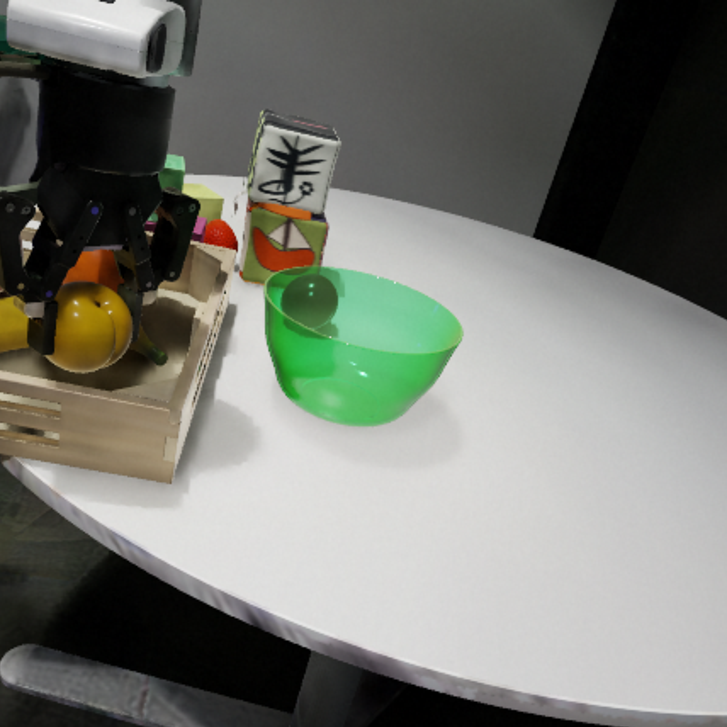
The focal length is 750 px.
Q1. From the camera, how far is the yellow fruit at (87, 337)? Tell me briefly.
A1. From where the picture was taken, the yellow fruit at (87, 337) is about 47.1 cm away.

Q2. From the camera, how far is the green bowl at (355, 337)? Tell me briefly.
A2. From where the picture was taken, the green bowl at (355, 337) is about 63.3 cm away.

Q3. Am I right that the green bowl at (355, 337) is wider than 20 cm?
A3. No

